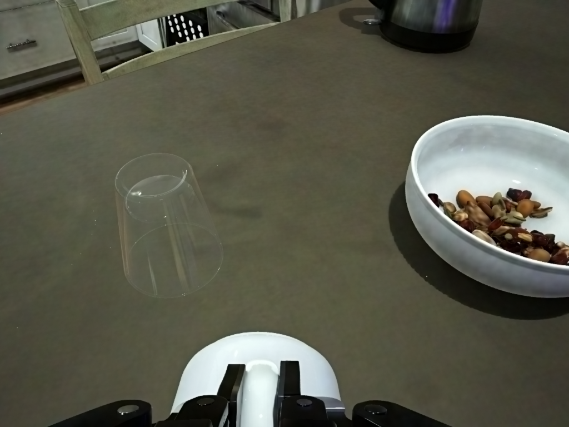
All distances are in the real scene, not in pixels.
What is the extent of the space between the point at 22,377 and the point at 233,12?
1.40 meters

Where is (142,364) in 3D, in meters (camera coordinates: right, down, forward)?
(-0.091, 0.096, 0.272)

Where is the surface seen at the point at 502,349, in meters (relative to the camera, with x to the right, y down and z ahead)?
(0.146, 0.091, 0.286)

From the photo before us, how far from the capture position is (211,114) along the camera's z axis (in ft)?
1.57

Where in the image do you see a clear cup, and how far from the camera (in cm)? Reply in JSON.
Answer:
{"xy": [174, 222], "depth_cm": 27.1}

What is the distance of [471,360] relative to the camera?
28.0 centimetres

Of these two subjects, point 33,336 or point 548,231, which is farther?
point 548,231

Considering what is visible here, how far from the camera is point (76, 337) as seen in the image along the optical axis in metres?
0.28

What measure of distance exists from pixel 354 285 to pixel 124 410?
0.23 metres

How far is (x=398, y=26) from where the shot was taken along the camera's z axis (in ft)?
1.96

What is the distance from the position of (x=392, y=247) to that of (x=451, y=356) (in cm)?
9.6

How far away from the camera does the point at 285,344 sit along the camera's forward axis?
19.5 cm

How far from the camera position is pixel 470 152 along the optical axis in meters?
0.38

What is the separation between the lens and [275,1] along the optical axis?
1256mm

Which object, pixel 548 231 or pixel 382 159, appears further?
pixel 382 159

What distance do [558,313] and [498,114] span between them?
0.882 feet

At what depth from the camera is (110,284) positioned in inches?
12.39

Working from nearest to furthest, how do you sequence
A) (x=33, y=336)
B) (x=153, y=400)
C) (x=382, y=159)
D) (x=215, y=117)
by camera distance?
(x=153, y=400), (x=33, y=336), (x=382, y=159), (x=215, y=117)
